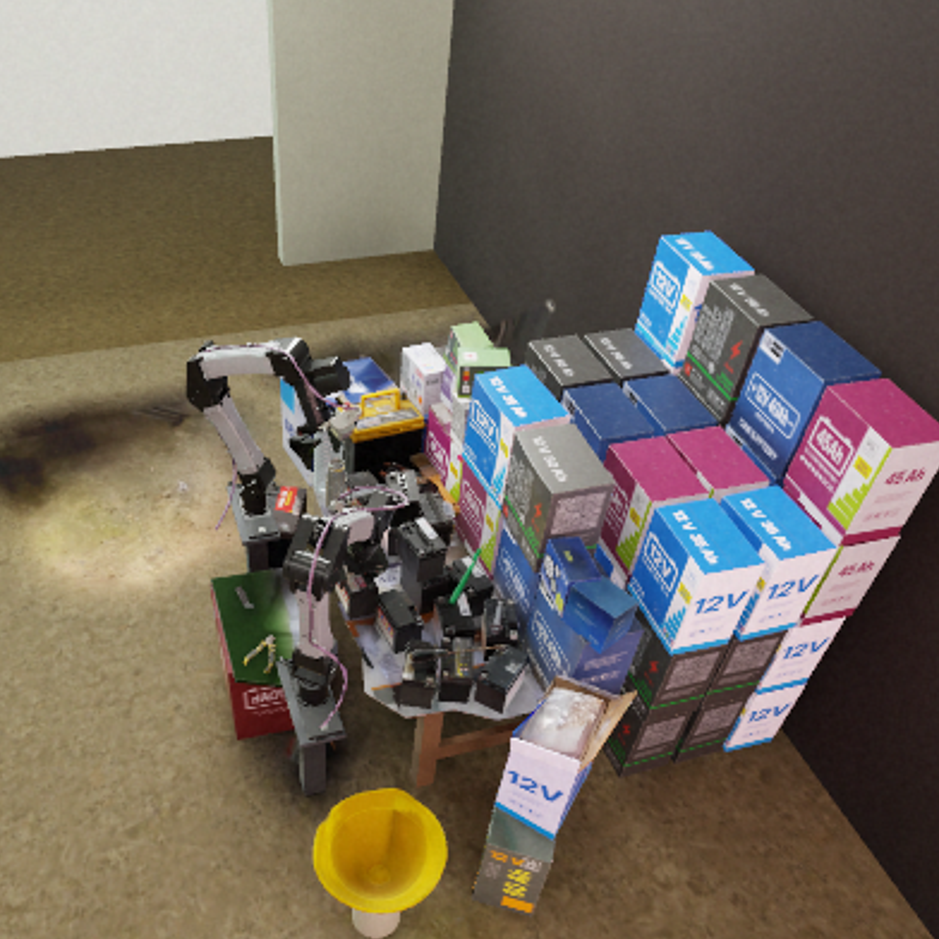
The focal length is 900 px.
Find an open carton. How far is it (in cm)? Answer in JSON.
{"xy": [544, 808], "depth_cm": 176.3}
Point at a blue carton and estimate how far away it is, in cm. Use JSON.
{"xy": [497, 425], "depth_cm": 192.1}
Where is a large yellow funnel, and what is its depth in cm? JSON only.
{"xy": [382, 841], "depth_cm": 183.2}
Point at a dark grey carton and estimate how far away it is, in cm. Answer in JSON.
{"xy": [556, 489], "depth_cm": 171.7}
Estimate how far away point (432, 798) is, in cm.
216.5
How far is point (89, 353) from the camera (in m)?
3.453
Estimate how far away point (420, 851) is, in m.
1.783
